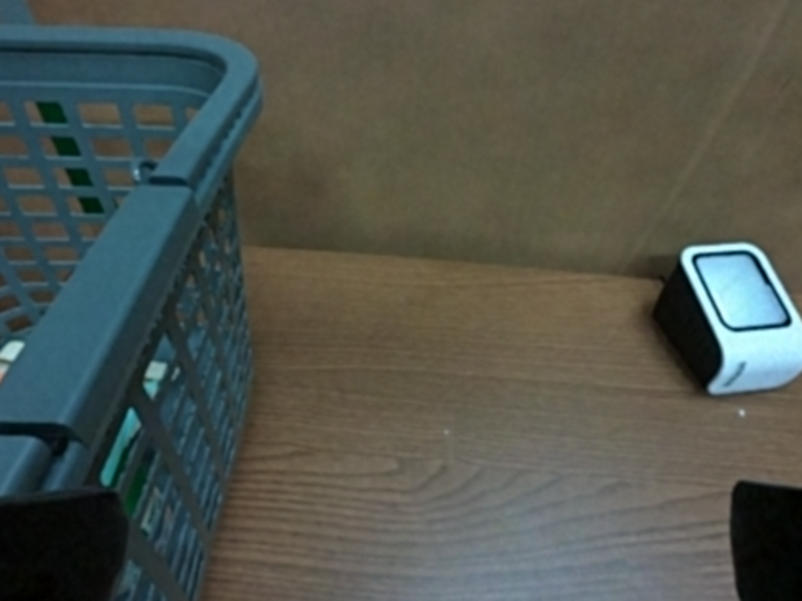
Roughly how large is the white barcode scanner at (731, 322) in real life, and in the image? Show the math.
Real size ≈ 14.6 cm
Edges: (684, 251), (774, 386)
Size in pixels = √((774 − 684)² + (386 − 251)²) = 162 px
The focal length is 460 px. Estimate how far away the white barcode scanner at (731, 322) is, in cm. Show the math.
Depth = focal length × real size / size in pixels = 460 × 14.6 / 162 = 41.5 cm
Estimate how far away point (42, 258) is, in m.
0.366
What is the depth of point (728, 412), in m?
0.416
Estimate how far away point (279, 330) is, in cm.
46.9
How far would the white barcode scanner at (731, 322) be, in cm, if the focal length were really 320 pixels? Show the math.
Depth = focal length × real size / size in pixels = 320 × 14.6 / 162 = 28.8 cm
